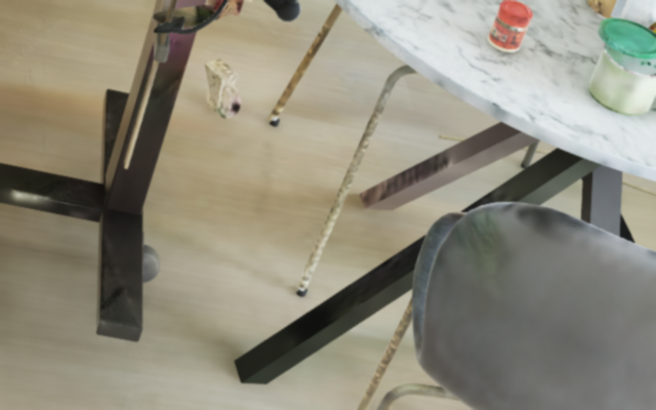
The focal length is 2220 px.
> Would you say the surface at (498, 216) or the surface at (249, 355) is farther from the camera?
surface at (249, 355)
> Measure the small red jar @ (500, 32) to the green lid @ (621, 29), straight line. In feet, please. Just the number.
0.5
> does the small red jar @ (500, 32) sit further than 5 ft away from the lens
Yep
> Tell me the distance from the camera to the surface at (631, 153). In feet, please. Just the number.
8.9
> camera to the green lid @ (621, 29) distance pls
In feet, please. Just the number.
9.3
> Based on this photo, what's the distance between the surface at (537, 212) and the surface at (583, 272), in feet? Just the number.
0.3
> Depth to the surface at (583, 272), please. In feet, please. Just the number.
8.1
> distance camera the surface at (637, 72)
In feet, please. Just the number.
9.3
